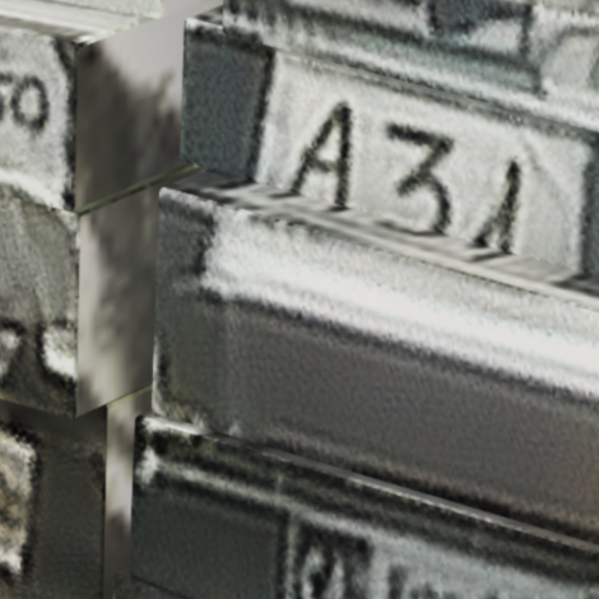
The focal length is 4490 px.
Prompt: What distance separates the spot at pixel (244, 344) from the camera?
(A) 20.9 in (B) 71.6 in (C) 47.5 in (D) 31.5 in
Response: (A)

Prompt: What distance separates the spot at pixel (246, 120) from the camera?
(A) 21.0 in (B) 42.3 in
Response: (A)

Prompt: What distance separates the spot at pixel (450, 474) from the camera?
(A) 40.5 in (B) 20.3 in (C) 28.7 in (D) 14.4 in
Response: (B)

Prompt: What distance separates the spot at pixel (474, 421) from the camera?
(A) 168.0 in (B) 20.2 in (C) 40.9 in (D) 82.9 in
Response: (B)

